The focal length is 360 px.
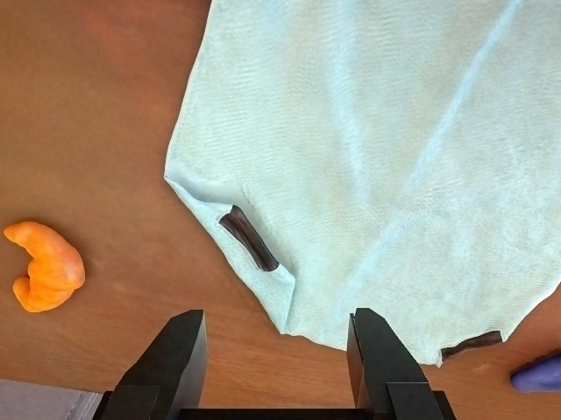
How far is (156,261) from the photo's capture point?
0.816ft

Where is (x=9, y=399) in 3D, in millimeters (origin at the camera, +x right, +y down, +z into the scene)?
(-955, 668, 1251)

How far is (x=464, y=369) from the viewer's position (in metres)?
0.291

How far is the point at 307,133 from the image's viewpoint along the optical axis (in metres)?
0.214

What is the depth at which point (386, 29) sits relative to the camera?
194 mm

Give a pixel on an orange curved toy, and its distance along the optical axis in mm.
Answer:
(53, 267), 223 mm

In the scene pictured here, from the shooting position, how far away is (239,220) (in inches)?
8.63

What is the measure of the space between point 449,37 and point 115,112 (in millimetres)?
196

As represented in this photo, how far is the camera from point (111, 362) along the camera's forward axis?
0.281 meters

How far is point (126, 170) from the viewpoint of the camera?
0.225m

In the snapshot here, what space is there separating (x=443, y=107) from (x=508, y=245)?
11.3 cm

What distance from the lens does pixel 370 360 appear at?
10.6 cm

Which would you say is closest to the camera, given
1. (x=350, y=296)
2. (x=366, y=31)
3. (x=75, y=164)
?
(x=366, y=31)

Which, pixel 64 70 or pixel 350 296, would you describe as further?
pixel 350 296

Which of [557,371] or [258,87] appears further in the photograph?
[557,371]

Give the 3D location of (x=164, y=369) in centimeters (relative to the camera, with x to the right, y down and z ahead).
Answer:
(-3.4, 4.6, 10.3)

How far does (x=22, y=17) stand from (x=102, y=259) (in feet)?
0.494

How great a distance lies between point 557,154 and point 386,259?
0.410 ft
